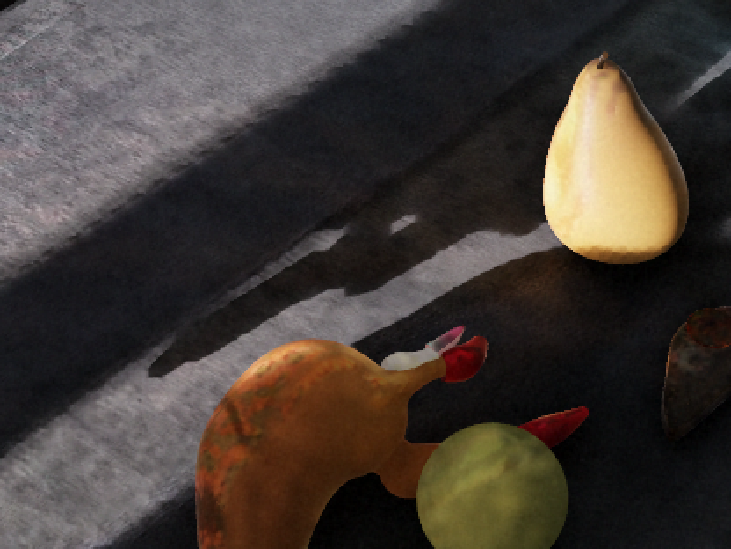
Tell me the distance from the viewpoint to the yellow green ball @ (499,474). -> approx. 885 mm
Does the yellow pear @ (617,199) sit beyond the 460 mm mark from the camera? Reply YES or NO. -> YES
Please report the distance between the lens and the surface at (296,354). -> approx. 923 mm
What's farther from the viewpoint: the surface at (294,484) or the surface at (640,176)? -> the surface at (640,176)
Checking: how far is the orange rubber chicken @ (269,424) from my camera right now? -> approx. 902 mm
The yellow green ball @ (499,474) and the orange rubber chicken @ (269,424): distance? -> approx. 101 mm
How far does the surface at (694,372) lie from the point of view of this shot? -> approx. 996 mm
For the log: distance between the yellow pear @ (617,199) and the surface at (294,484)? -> approx. 240 mm
